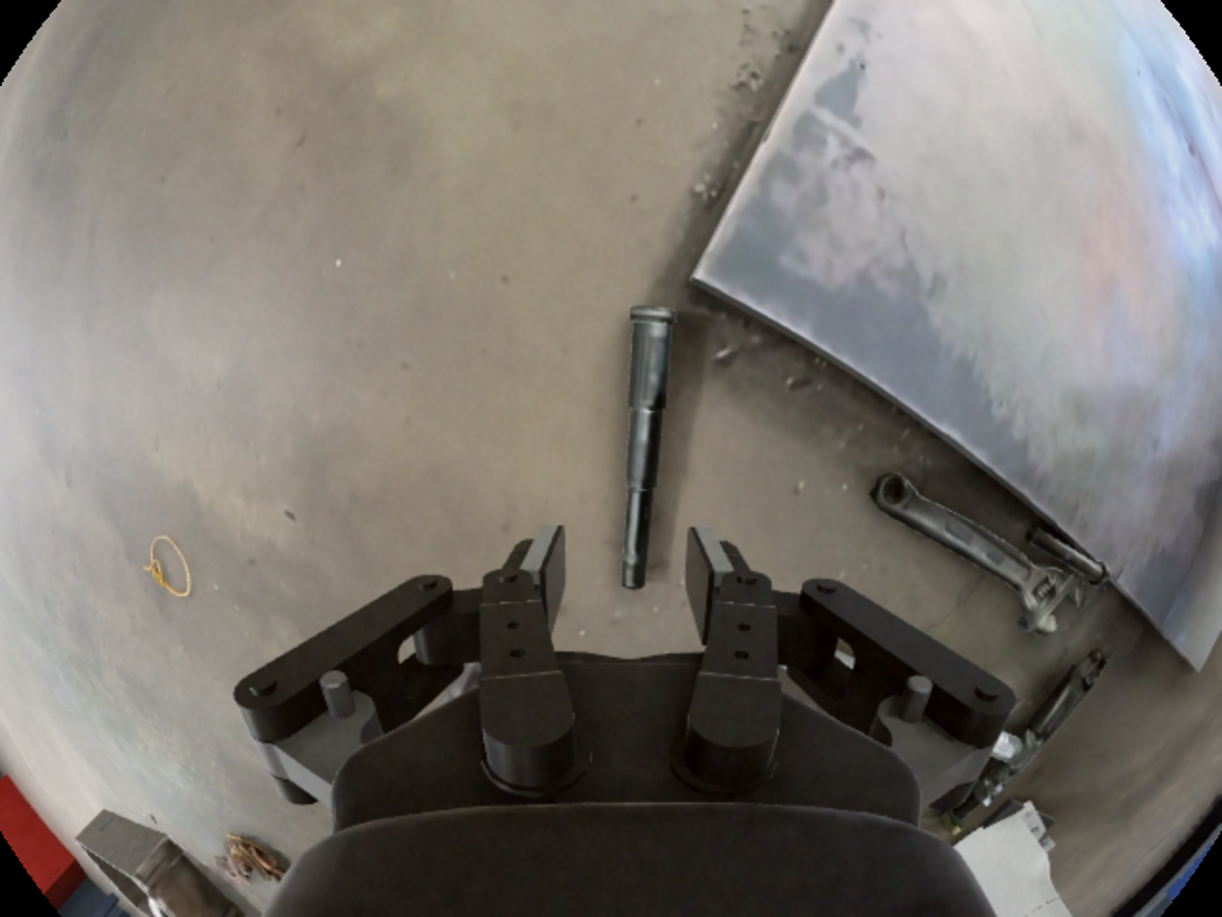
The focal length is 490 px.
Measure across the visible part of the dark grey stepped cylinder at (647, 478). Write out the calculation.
Actual size ≈ 15.8 cm
Edge pixels: (644, 586), (652, 307)
Apparent size = √((652 - 644)² + (586 - 307)²) = 279 px
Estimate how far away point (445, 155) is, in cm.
25.1
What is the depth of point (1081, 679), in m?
0.28
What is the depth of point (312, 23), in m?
0.23
